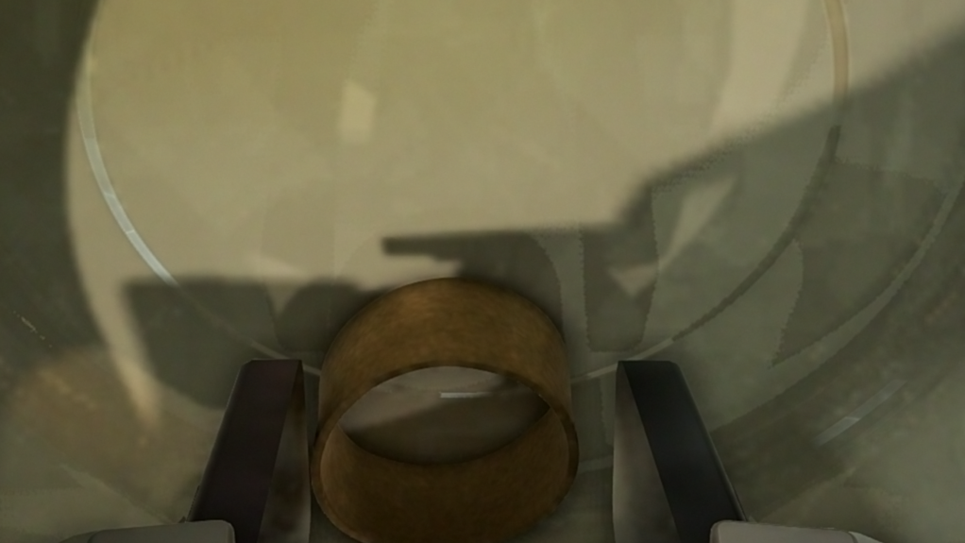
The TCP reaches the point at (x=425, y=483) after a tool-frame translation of 4 mm left, 12 mm down and 10 mm forward.
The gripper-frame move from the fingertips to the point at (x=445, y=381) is 2 mm left, 2 mm up and 9 mm forward.
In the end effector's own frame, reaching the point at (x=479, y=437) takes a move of 2 mm right, 7 mm down and 12 mm forward.
